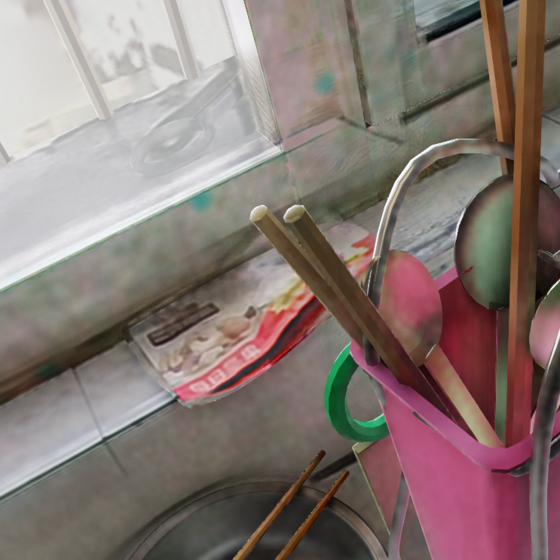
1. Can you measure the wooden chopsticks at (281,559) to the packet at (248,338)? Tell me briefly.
roughly 6.0 inches
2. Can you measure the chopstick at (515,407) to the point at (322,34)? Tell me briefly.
roughly 14.3 inches
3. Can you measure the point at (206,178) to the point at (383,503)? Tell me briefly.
roughly 12.4 inches
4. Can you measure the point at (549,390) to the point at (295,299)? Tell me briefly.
roughly 15.0 inches
